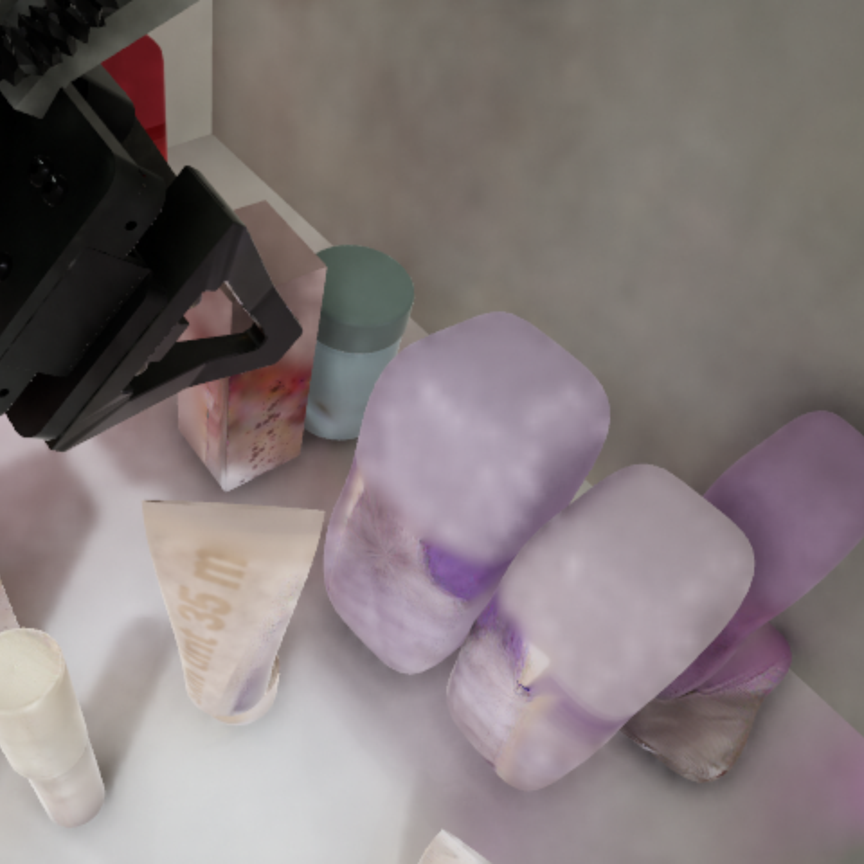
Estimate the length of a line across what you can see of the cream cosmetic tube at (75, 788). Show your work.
Actual span ≈ 1.9 cm
Edge pixels: (45, 810), (98, 772)
Span in the image = √((98 - 45)² + (810 - 772)²) = 65 px
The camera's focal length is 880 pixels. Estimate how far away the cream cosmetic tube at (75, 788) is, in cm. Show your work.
Depth = focal length × actual span / span in the image = 880 × 1.9 / 65 = 25.7 cm
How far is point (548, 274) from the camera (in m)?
0.34
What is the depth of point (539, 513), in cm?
22.7
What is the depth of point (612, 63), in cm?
27.2
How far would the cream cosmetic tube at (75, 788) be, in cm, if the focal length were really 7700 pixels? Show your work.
Depth = focal length × actual span / span in the image = 7700 × 1.9 / 65 = 225.1 cm
